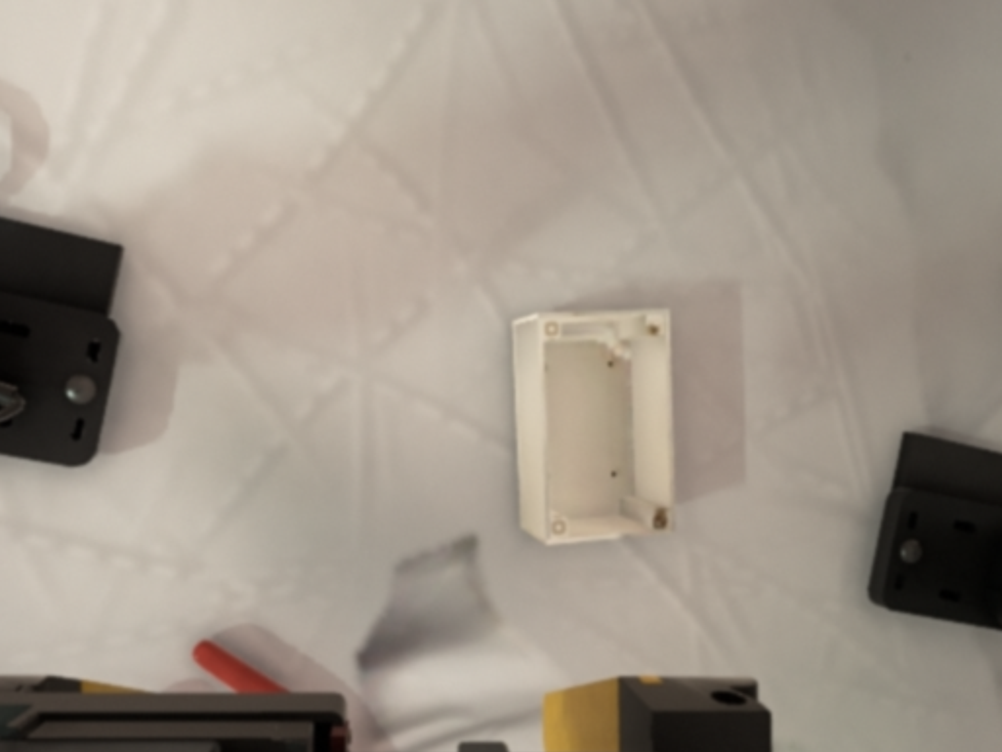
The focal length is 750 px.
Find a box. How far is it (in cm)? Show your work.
Location: (622, 370)
Edge pixels: (590, 310), (598, 538)
Size in pixels = sqrt((598 - 590)**2 + (538 - 310)**2) = 228 px
True size ~ 11.2 cm
Depth = focal length * true size / size in pixels = 750 * 11.2 / 228 = 36.8 cm
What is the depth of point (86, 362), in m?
0.332
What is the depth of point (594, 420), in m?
0.395
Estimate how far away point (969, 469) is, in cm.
43.4
